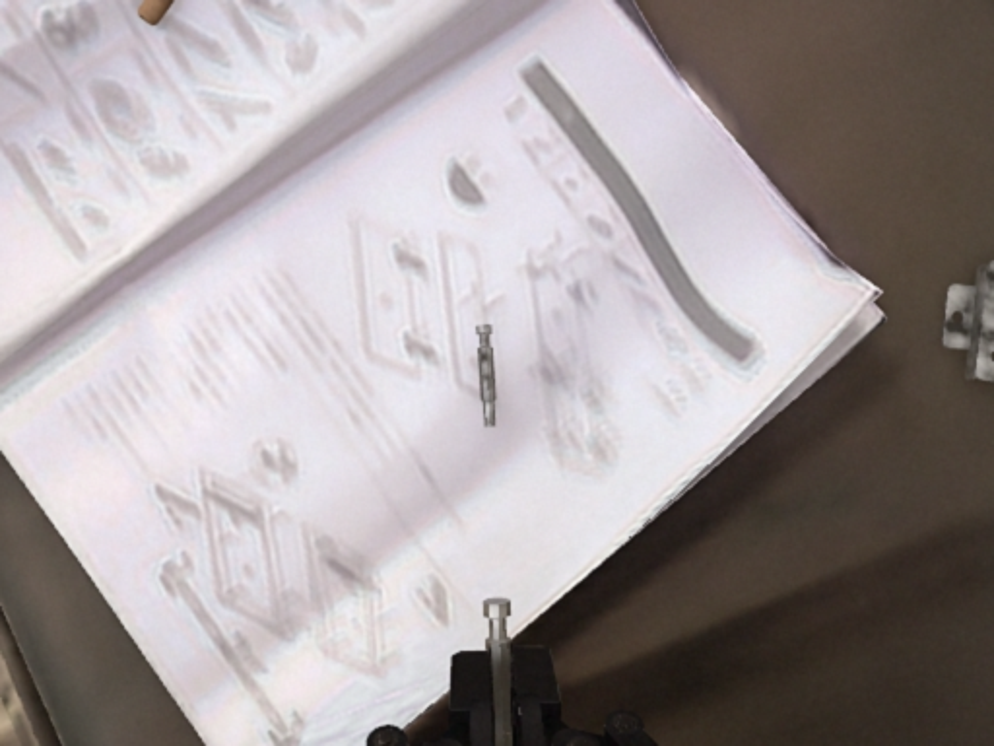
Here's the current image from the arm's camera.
1. I'm the arm. In my wrist camera, how far is the loose bolt at (488, 362) above or below where I'm pointing, in cm?
3.1 up
2. How far forward, along the gripper's axis, is the loose bolt at (488, 362) from the tips of the jaws, in cm?
12.2
